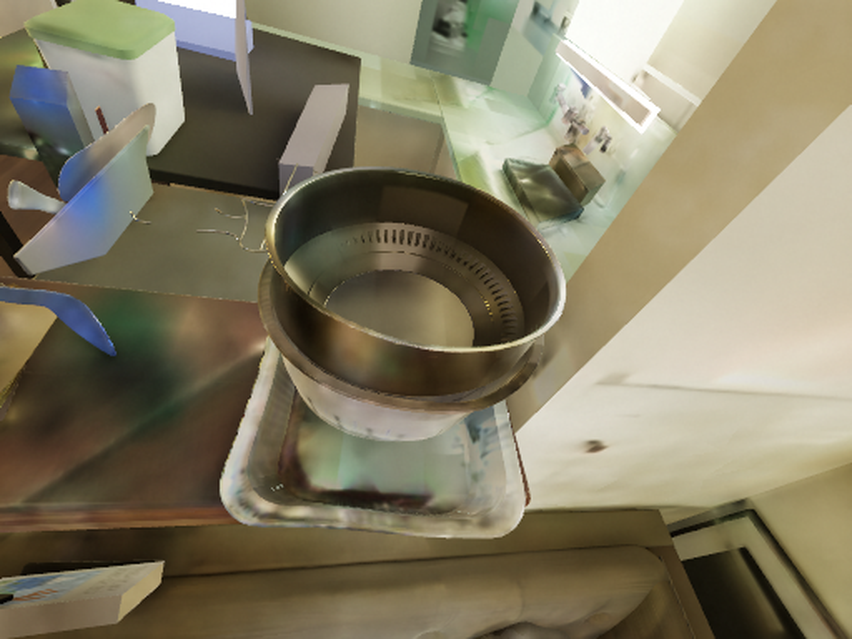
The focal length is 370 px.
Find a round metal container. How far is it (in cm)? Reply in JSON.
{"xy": [368, 238], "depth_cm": 39.9}
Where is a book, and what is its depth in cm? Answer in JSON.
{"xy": [69, 598], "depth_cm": 40.9}
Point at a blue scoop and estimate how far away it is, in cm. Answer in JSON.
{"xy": [92, 330], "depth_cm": 37.7}
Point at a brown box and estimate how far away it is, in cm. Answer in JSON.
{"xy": [584, 185], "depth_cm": 125.7}
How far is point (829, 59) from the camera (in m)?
0.192
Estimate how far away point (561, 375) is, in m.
0.380
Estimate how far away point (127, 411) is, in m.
0.363
